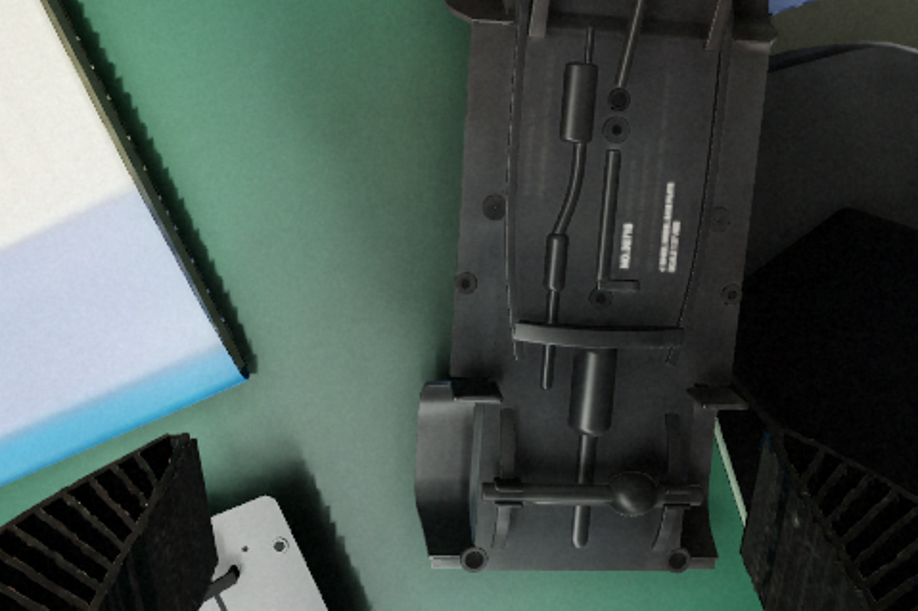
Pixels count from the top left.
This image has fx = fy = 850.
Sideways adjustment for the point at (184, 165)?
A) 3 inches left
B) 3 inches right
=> A
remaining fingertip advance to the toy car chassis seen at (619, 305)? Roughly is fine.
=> 2 inches.
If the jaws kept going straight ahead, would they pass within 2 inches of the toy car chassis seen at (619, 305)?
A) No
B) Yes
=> B
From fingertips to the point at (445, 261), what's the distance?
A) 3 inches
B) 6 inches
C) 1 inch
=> A
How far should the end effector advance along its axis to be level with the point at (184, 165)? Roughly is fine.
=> 3 inches.
